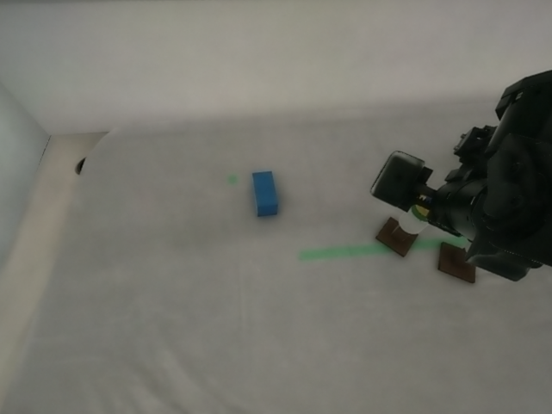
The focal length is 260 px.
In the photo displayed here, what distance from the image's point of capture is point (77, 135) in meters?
0.604

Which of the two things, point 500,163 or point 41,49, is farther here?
point 41,49

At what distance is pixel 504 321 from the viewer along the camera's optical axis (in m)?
0.432

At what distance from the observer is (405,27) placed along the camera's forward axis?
0.529 meters

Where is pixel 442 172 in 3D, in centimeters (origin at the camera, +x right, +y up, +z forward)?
(37.5, 7.7, 60.0)

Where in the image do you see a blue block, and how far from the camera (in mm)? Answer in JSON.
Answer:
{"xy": [264, 207], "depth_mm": 482}

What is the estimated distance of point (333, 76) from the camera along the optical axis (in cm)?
59.2

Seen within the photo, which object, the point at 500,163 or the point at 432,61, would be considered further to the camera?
the point at 432,61

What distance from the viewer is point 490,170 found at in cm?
17.1

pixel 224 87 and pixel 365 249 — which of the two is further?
pixel 224 87

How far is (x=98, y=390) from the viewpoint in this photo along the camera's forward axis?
345 millimetres

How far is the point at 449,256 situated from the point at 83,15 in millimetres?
755

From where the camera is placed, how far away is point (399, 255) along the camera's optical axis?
48.4cm

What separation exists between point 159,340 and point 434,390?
414 millimetres

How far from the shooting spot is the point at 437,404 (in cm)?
36.4

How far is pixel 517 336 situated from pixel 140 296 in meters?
0.617

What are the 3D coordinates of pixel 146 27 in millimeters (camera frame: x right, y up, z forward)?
(-227, 314, 455)

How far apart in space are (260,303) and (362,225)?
24.9 cm
